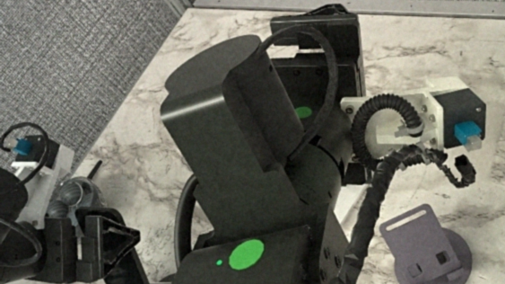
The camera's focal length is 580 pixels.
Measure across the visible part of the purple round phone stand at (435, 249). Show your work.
Real size ≈ 8.2 cm
Edge pixels: (394, 269), (462, 238)
Apparent size = √((462 - 394)² + (269 - 238)²) = 75 px
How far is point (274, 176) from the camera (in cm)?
28.7
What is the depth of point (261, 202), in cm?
29.8
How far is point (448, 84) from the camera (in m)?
0.404
